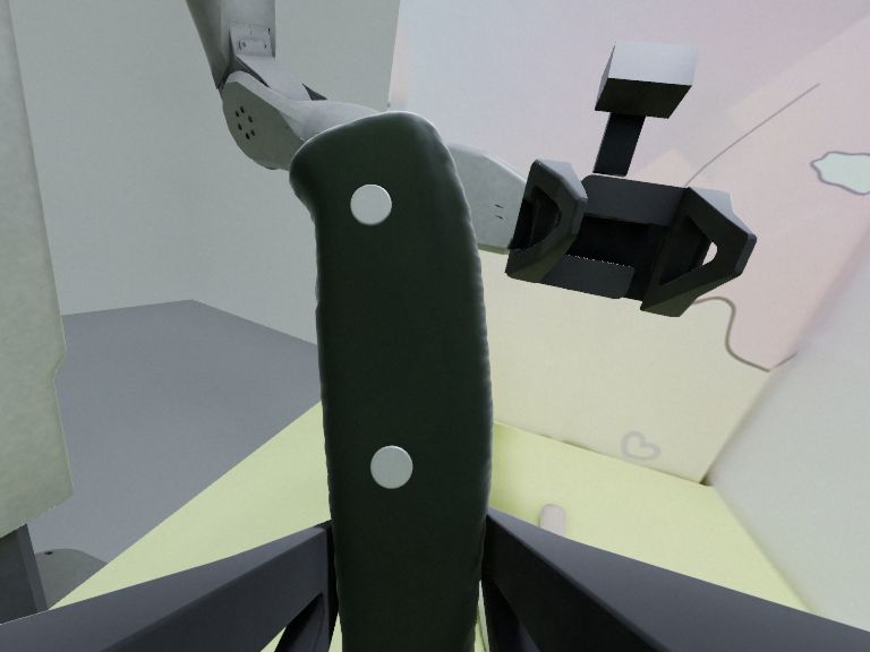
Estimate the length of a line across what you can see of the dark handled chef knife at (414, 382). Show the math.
Real span: about 3.1 cm
Opposite edges: (320, 393), (490, 374)
Span in the image = sqrt((490 - 320)^2 + (393 - 374)^2) = 171 px
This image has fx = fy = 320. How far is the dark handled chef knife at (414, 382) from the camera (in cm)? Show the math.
Depth = focal length * real span / span in the image = 320 * 3.1 / 171 = 5.8 cm
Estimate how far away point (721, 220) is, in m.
0.127
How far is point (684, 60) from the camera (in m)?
0.170
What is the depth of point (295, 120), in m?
0.380
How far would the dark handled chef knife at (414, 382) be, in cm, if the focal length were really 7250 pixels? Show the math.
Depth = focal length * real span / span in the image = 7250 * 3.1 / 171 = 131.4 cm
